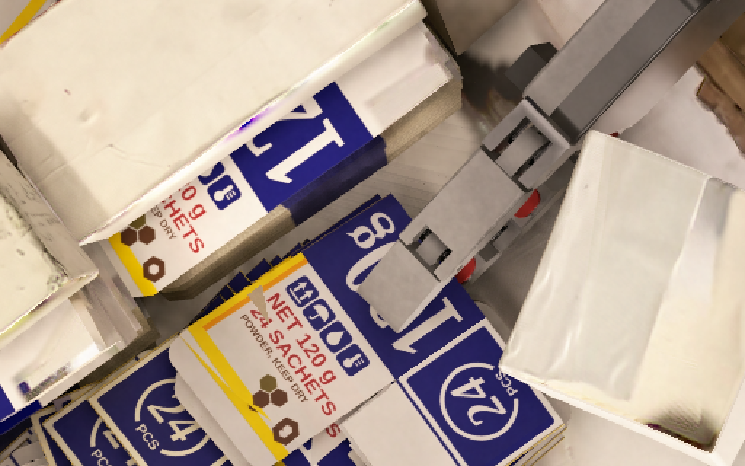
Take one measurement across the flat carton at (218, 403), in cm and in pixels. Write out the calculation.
Actual size ≈ 8.9 cm
Edge pixels: (168, 358), (282, 460)
Size in the image = √((282 − 168)² + (460 − 358)²) = 153 px
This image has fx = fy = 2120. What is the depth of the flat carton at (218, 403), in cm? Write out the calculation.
Depth = focal length × actual size ÷ size in the image = 2120 × 8.9 ÷ 153 = 123.3 cm
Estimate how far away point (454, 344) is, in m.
1.262
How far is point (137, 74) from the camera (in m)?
1.149
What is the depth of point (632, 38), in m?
1.119
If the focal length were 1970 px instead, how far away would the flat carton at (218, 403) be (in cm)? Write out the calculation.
Depth = focal length × actual size ÷ size in the image = 1970 × 8.9 ÷ 153 = 114.6 cm
